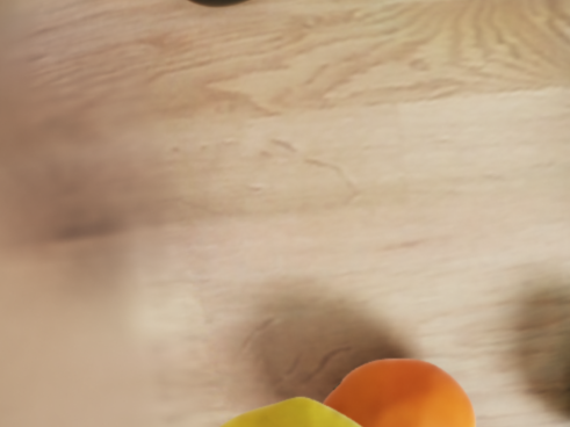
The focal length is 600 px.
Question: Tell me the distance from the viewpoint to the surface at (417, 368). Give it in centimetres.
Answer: I'd say 24.6 cm.

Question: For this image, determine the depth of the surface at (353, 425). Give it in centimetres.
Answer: Close to 16.1 cm.

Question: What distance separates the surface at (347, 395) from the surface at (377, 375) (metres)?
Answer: I get 0.015 m.

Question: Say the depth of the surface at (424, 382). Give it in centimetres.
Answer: Estimated at 23.8 cm.

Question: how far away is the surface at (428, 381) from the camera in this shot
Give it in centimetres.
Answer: That's 23.9 cm.

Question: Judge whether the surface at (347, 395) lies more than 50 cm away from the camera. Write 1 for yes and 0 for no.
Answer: 0

